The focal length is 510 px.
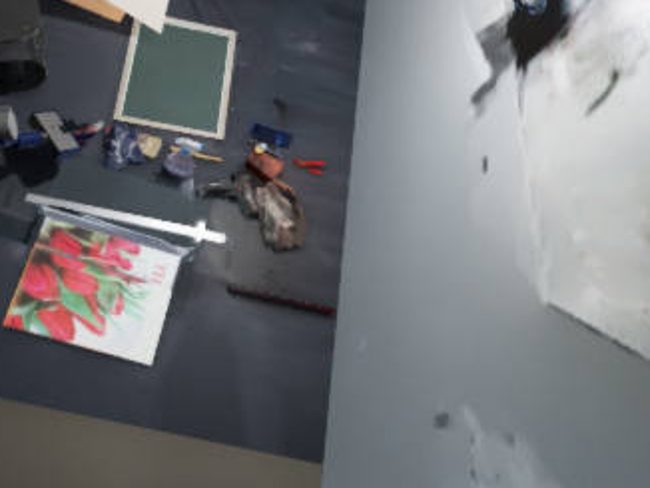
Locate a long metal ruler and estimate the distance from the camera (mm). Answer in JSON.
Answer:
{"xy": [138, 220], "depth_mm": 1518}

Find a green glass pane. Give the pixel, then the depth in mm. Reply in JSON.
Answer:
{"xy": [190, 90], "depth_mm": 1732}

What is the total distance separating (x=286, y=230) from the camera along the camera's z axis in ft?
5.496

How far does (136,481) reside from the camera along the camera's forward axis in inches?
51.57

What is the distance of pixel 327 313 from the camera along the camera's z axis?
1.655 meters

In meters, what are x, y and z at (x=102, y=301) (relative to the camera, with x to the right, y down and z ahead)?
(-0.662, 0.172, 1.396)

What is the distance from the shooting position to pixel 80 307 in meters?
1.367

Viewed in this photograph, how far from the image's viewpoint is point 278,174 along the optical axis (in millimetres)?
1741

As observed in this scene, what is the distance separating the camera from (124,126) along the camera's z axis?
62.44 inches

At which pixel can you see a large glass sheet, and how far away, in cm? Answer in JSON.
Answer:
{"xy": [96, 180], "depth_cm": 150.5}

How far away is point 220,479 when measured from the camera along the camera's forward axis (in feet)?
4.588

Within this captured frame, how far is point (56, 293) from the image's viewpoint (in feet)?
4.431
